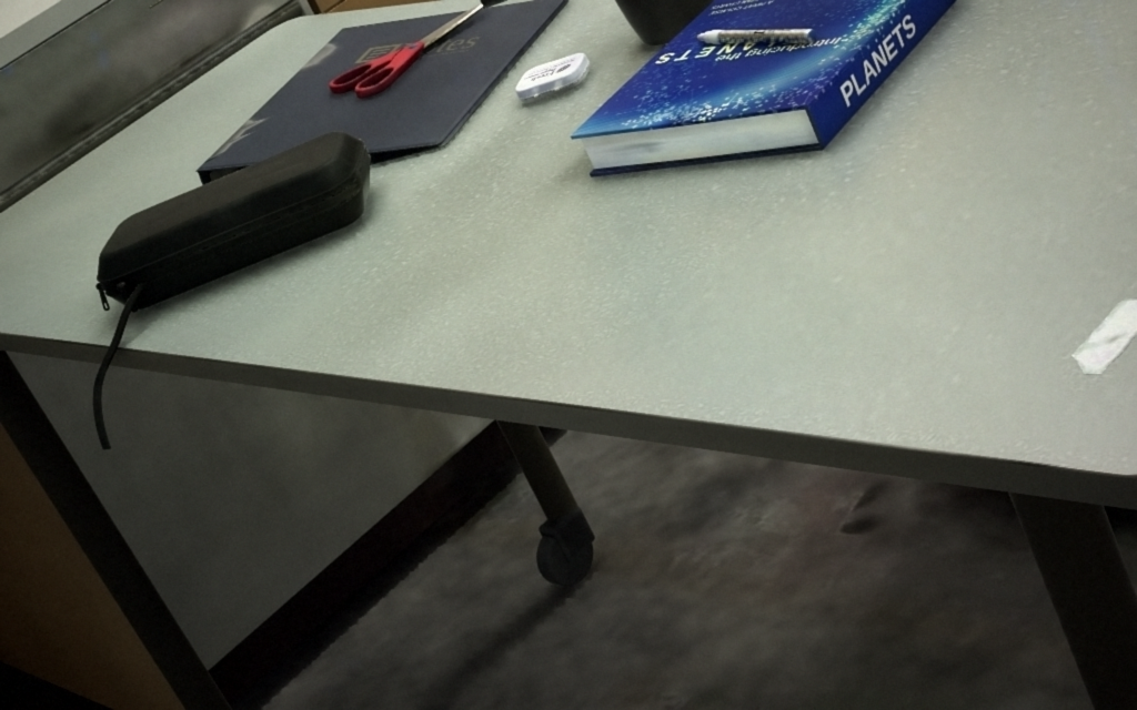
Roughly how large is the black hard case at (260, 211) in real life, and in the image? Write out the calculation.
Physical size ≈ 24.0 cm
Edge pixels: (96, 280), (369, 166)
Size in pixels = sqrt((369 - 96)^2 + (280 - 166)^2) = 296 px
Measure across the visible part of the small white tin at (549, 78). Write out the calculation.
Physical size ≈ 6.6 cm
Edge pixels: (515, 90), (589, 66)
Size in pixels = sqrt((589 - 515)^2 + (90 - 66)^2) = 78 px
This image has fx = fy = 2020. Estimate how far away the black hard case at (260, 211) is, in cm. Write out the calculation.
Depth = focal length * physical size / size in pixels = 2020 * 24.0 / 296 = 163.8 cm
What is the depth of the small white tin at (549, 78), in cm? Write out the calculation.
Depth = focal length * physical size / size in pixels = 2020 * 6.6 / 78 = 170.9 cm
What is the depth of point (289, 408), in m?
2.549
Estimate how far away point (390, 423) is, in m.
2.651
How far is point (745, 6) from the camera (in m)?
1.565
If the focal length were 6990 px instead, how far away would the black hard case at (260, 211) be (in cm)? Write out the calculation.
Depth = focal length * physical size / size in pixels = 6990 * 24.0 / 296 = 566.8 cm
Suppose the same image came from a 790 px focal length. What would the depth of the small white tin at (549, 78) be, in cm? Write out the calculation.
Depth = focal length * physical size / size in pixels = 790 * 6.6 / 78 = 66.8 cm
